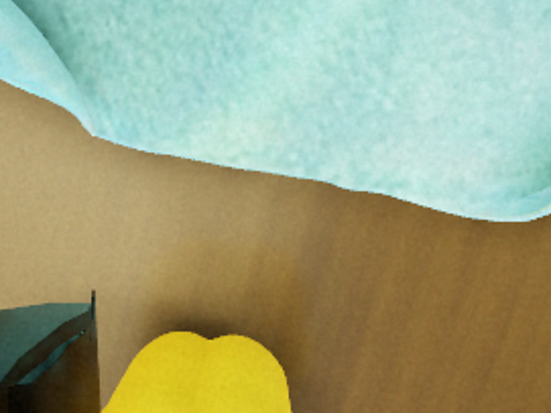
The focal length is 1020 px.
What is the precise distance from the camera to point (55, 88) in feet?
0.681

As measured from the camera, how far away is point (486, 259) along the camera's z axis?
0.230 m

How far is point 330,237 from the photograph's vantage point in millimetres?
229

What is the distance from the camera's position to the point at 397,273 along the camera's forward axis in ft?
0.761

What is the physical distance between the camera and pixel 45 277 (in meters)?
0.235

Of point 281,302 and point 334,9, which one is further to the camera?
point 281,302

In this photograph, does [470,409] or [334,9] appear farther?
[470,409]

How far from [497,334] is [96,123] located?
4.06 inches

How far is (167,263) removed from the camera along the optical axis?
0.233 m

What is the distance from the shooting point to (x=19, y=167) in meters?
0.226

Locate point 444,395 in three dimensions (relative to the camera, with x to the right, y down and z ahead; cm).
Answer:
(4.0, 4.5, 24.2)

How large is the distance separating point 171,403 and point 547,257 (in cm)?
9.1

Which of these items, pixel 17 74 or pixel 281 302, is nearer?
pixel 17 74

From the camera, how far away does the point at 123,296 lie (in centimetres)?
23.6

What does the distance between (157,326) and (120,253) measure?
0.020 meters

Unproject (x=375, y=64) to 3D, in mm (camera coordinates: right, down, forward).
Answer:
(21, -30, 213)

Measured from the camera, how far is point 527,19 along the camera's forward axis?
0.685 feet

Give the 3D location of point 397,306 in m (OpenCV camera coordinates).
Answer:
(0.028, 0.023, 0.235)

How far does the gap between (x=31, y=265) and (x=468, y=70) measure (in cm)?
10.7

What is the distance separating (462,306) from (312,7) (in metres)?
0.078

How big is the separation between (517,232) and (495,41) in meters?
0.044
